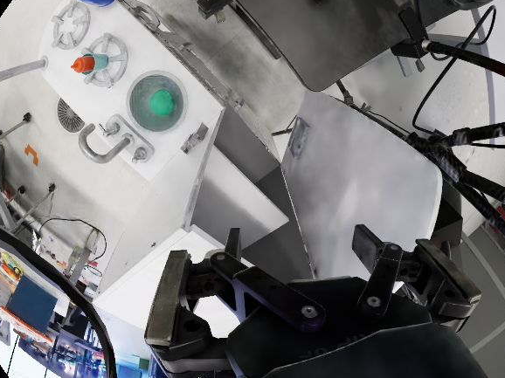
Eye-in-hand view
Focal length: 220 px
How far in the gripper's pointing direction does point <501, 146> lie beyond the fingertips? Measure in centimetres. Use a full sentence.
The axial distance from the jaws to point <501, 146> is 1.1 cm.
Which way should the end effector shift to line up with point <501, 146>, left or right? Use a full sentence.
Relative to the gripper, point <501, 146> is on the right.
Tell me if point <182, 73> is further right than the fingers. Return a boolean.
false
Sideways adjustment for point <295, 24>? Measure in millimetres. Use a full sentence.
Lining my fingers up with point <295, 24> takes a sideways move of 12 mm to the right.
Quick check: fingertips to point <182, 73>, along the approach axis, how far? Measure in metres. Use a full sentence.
Along where the gripper points, the separation between its tips and point <182, 73> is 0.326 m.
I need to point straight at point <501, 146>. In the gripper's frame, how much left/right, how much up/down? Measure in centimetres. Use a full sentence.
The in-plane displacement from the gripper axis to point <501, 146> amounts to 29.1 cm to the right and 8.9 cm up.
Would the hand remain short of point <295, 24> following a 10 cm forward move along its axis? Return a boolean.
false
